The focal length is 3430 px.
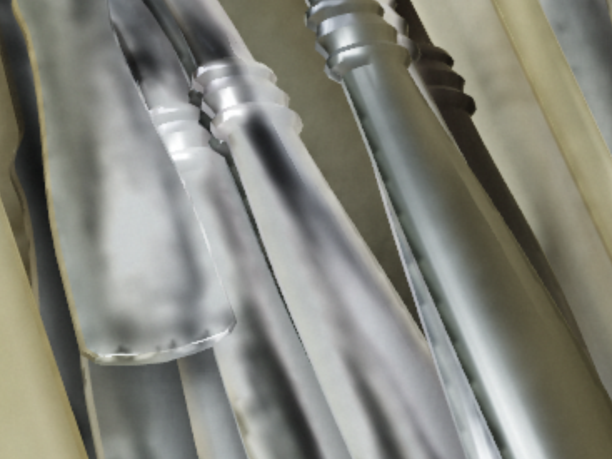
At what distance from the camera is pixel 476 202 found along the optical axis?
16.06 inches

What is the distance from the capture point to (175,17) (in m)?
0.429

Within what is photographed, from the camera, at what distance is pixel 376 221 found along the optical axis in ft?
1.452

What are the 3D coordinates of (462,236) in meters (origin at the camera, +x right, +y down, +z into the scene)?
(0.018, 0.001, 0.403)

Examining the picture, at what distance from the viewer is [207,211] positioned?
0.415 m

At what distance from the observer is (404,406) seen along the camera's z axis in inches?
15.75

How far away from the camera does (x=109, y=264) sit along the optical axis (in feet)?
1.338

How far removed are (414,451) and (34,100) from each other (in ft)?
0.256

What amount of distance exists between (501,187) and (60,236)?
0.055m

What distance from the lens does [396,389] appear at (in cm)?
40.1

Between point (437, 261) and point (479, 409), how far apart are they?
0.062 ft

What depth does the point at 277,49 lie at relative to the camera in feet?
1.508

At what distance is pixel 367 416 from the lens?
1.302 ft

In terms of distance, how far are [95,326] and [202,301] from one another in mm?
13

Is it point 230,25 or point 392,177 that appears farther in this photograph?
point 230,25

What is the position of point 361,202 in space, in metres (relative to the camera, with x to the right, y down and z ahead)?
(0.007, -0.003, 0.444)

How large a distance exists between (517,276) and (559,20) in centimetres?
4.5

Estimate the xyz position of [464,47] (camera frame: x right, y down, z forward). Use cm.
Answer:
(2.0, -2.3, 43.4)

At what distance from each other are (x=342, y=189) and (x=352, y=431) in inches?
2.27
